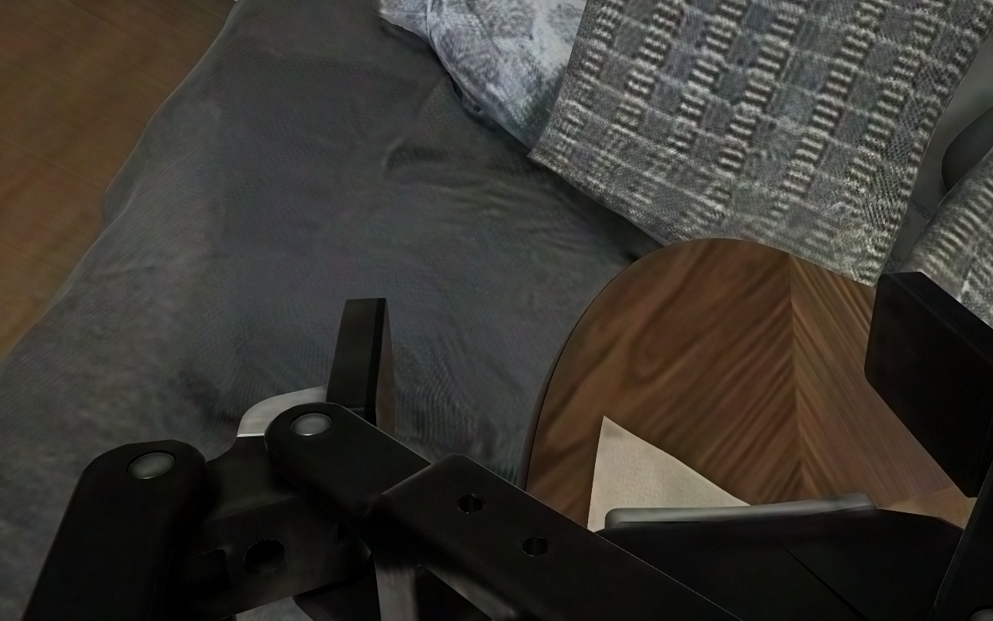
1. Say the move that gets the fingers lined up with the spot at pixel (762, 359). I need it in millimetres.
right 145 millimeters, down 171 millimeters
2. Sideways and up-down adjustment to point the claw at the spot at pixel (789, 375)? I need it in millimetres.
right 163 millimeters, down 183 millimeters
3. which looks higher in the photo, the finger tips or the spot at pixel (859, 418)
the finger tips
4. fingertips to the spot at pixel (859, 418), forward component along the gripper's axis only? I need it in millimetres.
~291 millimeters
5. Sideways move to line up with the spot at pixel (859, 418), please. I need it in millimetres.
right 212 millimeters
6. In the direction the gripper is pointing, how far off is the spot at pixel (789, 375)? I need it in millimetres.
~287 millimeters
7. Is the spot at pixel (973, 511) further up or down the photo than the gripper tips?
down
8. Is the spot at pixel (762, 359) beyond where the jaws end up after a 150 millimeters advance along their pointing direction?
yes
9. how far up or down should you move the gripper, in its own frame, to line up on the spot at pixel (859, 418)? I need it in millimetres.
down 217 millimeters
